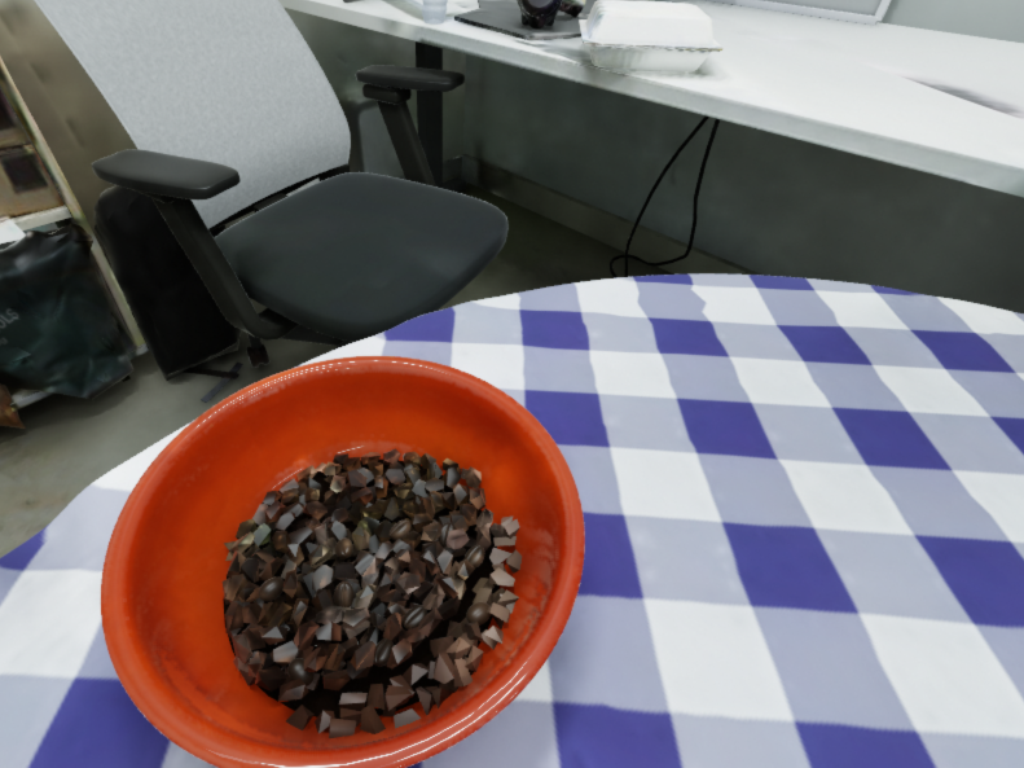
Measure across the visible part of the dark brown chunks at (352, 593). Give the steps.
Physical size: about 10.8 cm
Endpoints: (224, 606), (513, 578)
Size in the image = sqrt((513 - 224)^2 + (606 - 578)^2) = 290 px
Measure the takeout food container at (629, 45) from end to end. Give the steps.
Physical size: about 19.5 cm
Endpoints: (581, 31), (713, 38)
Size in the image = sqrt((713 - 581)^2 + (38 - 31)^2) = 132 px
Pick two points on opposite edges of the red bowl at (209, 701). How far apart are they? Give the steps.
Physical size: about 15.7 cm
Endpoints: (105, 562), (583, 562)
Size in the image = 583 - 105 = 478 px
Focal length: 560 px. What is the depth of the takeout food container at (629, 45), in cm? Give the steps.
Distance from the camera = focal length * physical size / size in the image = 560 * 19.5 / 132 = 82.7 cm
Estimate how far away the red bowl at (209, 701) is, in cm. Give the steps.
Distance from the camera = focal length * physical size / size in the image = 560 * 15.7 / 478 = 18.4 cm
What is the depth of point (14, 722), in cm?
19.7
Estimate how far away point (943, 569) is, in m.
0.245
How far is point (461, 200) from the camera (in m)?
1.133
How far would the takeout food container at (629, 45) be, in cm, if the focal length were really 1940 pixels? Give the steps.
Distance from the camera = focal length * physical size / size in the image = 1940 * 19.5 / 132 = 286.6 cm
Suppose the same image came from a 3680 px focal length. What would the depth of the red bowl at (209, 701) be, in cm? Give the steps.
Distance from the camera = focal length * physical size / size in the image = 3680 * 15.7 / 478 = 120.9 cm
